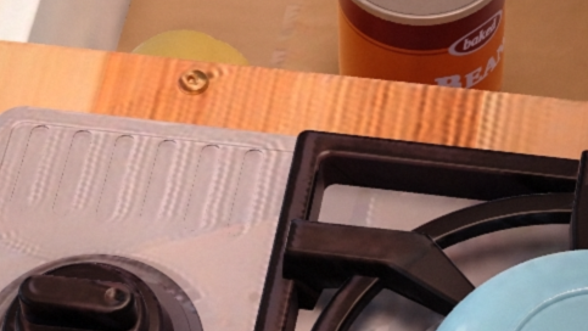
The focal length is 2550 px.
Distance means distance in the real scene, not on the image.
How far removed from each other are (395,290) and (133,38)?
213mm

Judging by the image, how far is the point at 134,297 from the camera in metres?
0.51

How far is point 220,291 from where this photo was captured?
0.54 m

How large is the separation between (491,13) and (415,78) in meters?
0.03

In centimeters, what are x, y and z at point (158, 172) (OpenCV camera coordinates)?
(-3.0, 0.1, 56.0)

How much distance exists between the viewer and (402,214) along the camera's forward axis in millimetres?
550

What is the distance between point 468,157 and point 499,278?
6.4cm

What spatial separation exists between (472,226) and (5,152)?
108 millimetres

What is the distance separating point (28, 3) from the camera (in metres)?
0.62

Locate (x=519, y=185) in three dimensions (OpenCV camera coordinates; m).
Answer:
(0.048, 0.004, 0.545)

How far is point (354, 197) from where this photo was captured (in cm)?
55.3

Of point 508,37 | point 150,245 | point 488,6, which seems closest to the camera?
point 150,245

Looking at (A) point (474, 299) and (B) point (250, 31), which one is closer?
(A) point (474, 299)

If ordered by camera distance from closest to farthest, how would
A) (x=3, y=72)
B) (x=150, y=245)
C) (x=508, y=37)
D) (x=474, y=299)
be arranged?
(x=474, y=299) → (x=150, y=245) → (x=3, y=72) → (x=508, y=37)

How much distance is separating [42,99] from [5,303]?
0.07 meters

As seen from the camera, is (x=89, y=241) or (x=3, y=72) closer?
(x=89, y=241)

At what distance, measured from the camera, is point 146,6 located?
0.72m

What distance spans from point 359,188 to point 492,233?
31 mm

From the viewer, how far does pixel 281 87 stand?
1.932 ft

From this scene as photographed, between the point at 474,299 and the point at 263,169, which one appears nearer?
the point at 474,299

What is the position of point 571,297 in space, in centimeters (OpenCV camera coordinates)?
(5.2, 2.5, 47.8)

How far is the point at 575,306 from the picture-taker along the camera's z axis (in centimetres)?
47.7

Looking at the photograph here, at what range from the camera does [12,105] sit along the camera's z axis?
58.9cm
